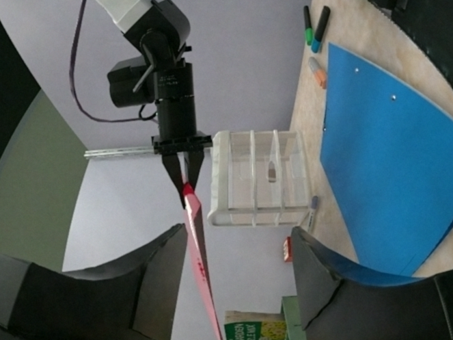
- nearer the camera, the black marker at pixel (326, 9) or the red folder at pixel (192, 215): the red folder
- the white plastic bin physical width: 25 cm
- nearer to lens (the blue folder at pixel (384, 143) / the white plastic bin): the blue folder
